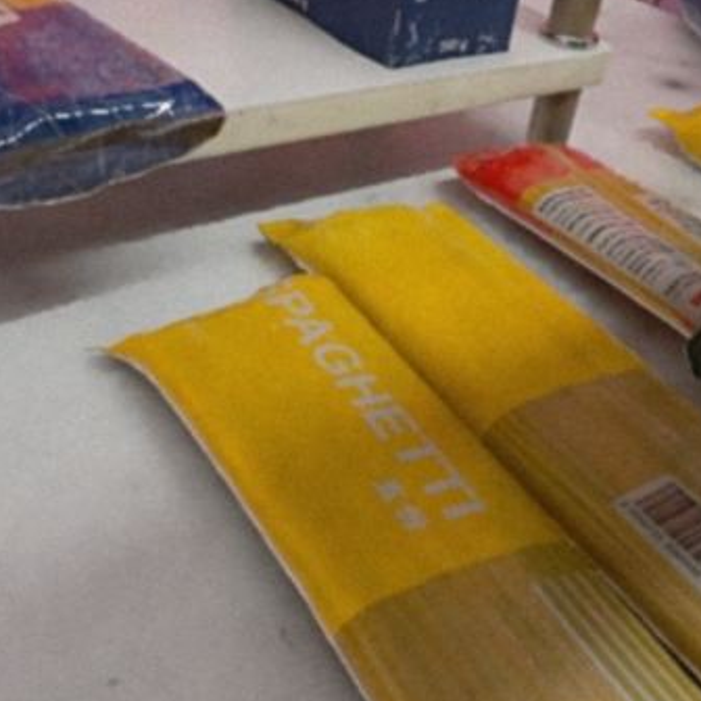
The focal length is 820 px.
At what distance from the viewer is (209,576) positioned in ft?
0.741

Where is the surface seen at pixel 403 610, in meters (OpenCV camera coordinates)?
(0.013, 0.063, 0.188)

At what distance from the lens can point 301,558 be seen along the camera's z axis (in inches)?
8.00

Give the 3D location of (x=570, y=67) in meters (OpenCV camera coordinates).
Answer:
(0.107, -0.132, 0.419)

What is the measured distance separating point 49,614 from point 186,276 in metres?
0.170

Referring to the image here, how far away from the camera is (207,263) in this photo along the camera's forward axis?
36.0 cm

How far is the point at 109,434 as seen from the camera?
27.0 centimetres

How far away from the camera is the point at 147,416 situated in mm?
279

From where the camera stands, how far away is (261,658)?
0.206m

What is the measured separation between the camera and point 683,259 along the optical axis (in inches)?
13.52

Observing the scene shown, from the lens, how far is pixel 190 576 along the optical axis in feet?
0.740

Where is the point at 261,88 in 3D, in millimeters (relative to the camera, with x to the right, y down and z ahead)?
(-33, -98, 341)

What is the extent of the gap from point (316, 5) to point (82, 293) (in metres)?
0.173

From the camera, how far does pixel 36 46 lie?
271 mm

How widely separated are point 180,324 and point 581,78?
0.842 ft

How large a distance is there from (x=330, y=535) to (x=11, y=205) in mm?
124
